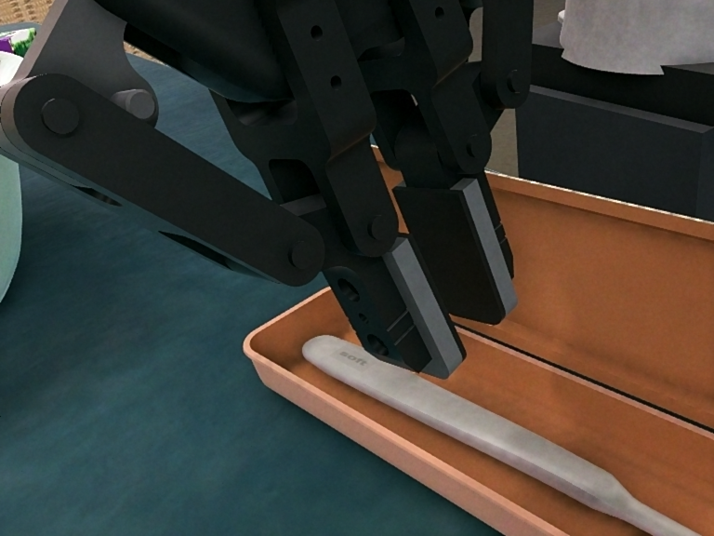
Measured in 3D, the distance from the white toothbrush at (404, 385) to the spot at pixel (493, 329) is 3.2 cm.
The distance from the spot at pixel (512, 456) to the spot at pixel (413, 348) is 5.5 cm.
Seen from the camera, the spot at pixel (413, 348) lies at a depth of 16.3 cm.
